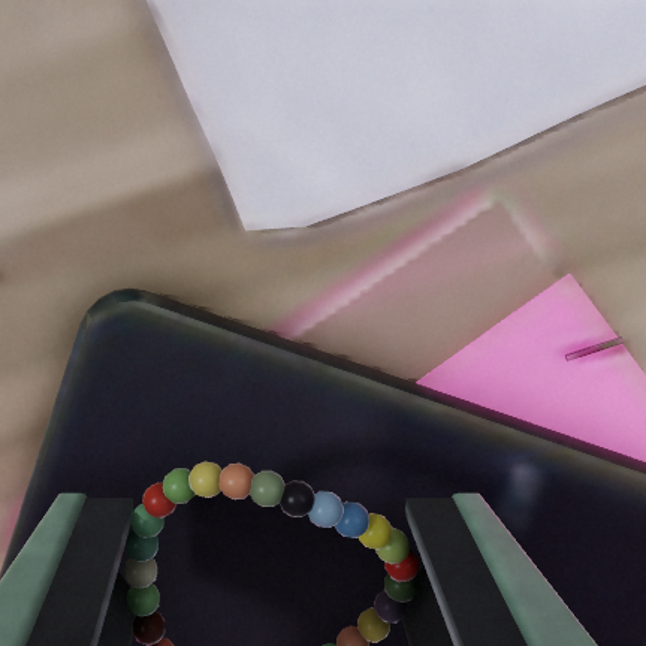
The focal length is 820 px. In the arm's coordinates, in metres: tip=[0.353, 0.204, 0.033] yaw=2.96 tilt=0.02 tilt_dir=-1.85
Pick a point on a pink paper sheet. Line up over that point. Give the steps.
Pink paper sheet: pixel (500, 370)
Going straight down, the gripper lands at: (266, 488)
Error right in the picture ≈ 0.045 m
Error up in the picture ≈ 0.021 m
Picture right, in the arm's axes = (cos(yaw), sin(yaw)) = (cos(2.96), sin(2.96)) = (-0.984, 0.181)
Picture up, in the arm's axes = (-sin(yaw), cos(yaw)) = (-0.181, -0.984)
Move = error right × picture right + error up × picture up = 0.045 × (-0.984, 0.181) + 0.021 × (-0.181, -0.984) = (-0.048, -0.013) m
New position = tip + move = (0.353, 0.204) + (-0.048, -0.013) = (0.305, 0.191) m
Length of the move = √((-0.048)² + (-0.013)²) = 0.050 m
Lined up before the move (within 0.02 m)? 0.050 ≥ 0.02, so no
